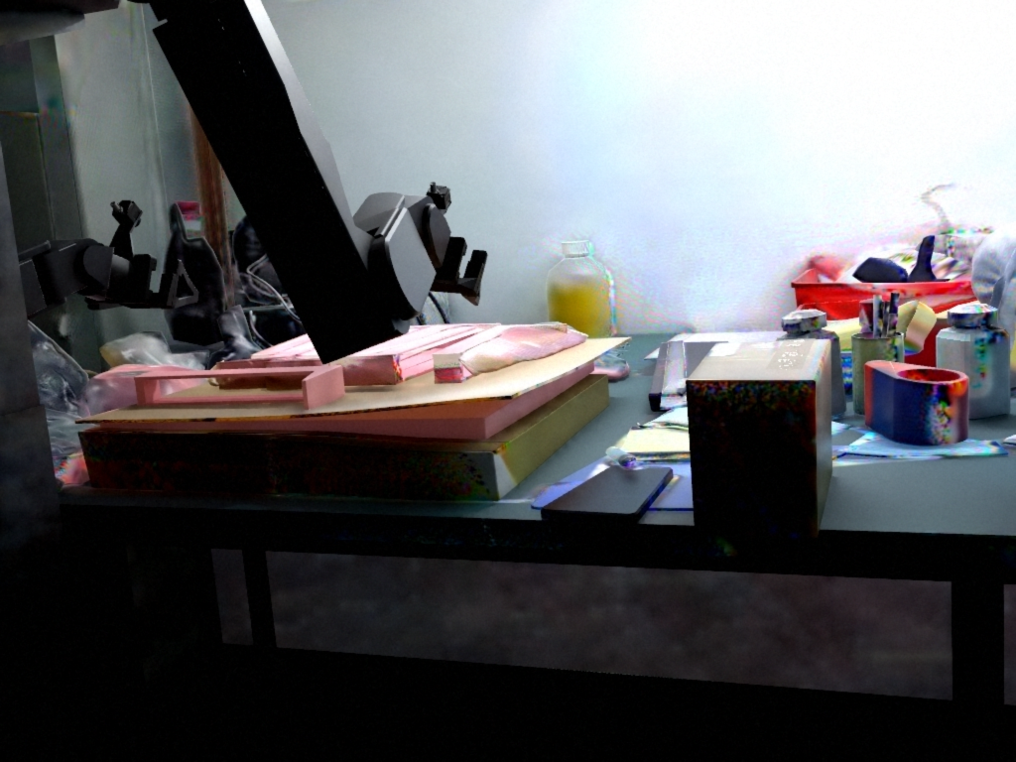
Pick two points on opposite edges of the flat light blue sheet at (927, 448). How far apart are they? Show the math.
Physical span ~ 15.9 cm
Endpoints: (854, 442), (998, 454)
Span in pixels = sqrt((998 - 854)**2 + (454 - 442)**2) = 144 px
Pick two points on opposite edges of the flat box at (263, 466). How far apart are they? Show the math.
Physical span ~ 60.1 cm
Endpoints: (91, 485), (575, 434)
Span in pixels = sqrt((575 - 91)**2 + (485 - 434)**2) = 487 px
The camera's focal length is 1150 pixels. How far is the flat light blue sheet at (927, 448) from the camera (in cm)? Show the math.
Depth = focal length * physical span / span in pixels = 1150 * 15.9 / 144 = 127.0 cm
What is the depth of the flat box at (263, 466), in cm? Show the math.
Depth = focal length * physical span / span in pixels = 1150 * 60.1 / 487 = 141.9 cm
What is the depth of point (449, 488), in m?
1.24
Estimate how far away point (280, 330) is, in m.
2.48
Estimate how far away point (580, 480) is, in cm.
127.3
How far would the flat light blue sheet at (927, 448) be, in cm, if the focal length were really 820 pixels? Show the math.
Depth = focal length * physical span / span in pixels = 820 * 15.9 / 144 = 90.5 cm
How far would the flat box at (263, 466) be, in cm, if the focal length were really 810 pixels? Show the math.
Depth = focal length * physical span / span in pixels = 810 * 60.1 / 487 = 100.0 cm
